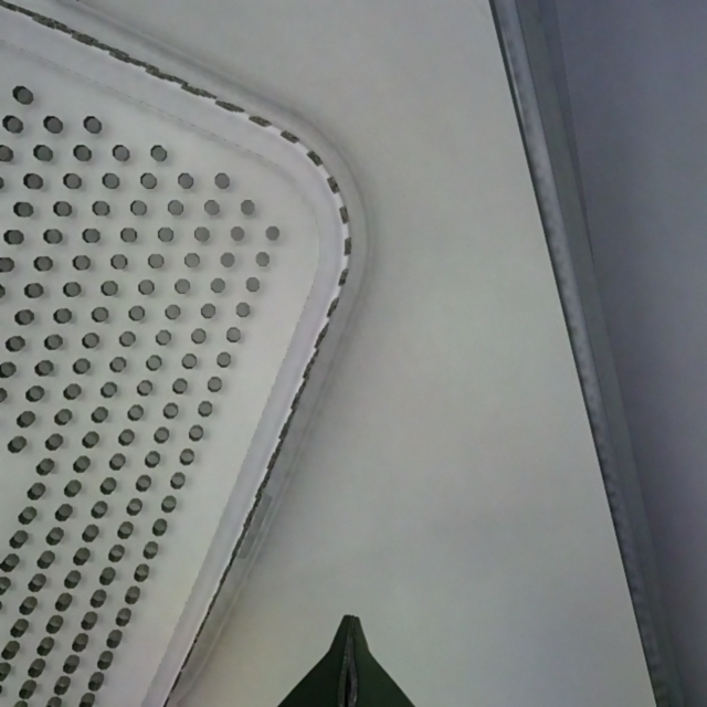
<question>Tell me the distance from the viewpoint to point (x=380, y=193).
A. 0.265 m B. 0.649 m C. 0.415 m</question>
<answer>A</answer>
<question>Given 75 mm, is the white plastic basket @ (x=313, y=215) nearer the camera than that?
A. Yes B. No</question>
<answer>B</answer>
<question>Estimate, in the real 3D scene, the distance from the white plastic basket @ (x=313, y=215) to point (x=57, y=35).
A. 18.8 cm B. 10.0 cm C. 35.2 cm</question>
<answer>B</answer>
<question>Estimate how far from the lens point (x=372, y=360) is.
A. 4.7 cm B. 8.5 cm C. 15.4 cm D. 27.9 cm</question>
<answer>D</answer>
